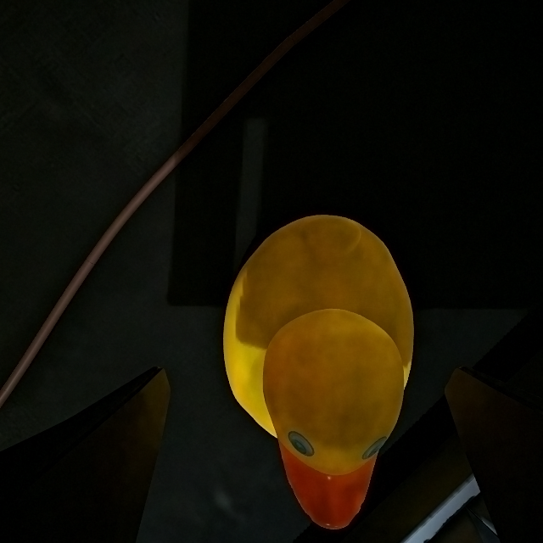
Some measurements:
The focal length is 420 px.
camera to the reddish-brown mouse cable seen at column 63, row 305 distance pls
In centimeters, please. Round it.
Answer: 15 cm
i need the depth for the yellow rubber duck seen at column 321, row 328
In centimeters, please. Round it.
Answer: 9 cm
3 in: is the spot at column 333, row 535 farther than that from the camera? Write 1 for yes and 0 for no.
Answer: 1
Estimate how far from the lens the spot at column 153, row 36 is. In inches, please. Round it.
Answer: 6 in
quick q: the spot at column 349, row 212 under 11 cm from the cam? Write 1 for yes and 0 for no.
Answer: 0
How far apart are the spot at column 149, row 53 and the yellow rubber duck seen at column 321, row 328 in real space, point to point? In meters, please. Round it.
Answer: 0.12 m
